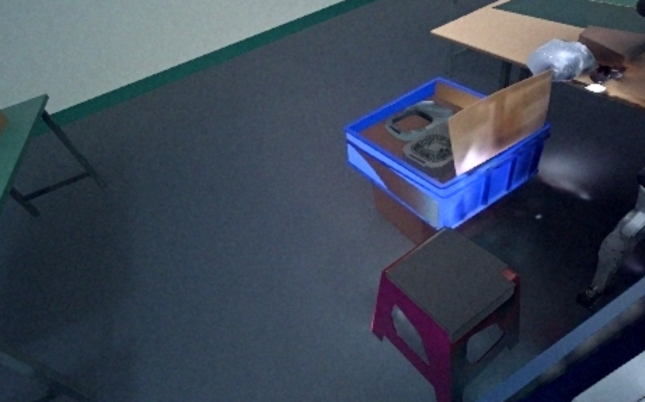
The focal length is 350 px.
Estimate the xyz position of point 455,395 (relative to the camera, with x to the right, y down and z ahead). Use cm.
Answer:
(44.8, 64.3, 114.3)

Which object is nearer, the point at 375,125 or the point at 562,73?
the point at 562,73

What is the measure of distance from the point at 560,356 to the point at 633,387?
0.556 feet

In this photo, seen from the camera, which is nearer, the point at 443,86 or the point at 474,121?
the point at 474,121

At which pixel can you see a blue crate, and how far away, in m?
(467,199), 1.254 m

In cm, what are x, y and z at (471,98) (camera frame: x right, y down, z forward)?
(68.3, -45.7, 156.6)

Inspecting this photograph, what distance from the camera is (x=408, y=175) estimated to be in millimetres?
1311

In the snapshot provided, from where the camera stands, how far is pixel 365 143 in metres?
1.47

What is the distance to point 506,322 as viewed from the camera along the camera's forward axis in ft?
3.74

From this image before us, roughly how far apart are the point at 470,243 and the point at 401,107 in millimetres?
830

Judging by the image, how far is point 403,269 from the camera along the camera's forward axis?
3.629ft

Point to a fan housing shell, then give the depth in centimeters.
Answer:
(438, 114), 156.9 centimeters

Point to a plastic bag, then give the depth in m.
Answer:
(558, 53), 1.214 m

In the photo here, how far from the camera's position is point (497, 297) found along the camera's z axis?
97.5 cm

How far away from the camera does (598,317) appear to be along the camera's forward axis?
0.60 metres

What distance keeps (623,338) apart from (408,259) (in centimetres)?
54.7

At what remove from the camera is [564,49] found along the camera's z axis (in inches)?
48.26

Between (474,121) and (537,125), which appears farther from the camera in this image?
(537,125)

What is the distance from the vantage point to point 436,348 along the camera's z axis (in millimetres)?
1048

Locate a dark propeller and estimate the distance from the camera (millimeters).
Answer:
(610, 73), 1160 millimeters

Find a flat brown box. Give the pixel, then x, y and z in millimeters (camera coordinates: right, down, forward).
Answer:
(613,44), at (1040, -555, 1230)

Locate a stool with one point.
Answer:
[460, 280]

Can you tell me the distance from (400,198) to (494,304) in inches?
22.74
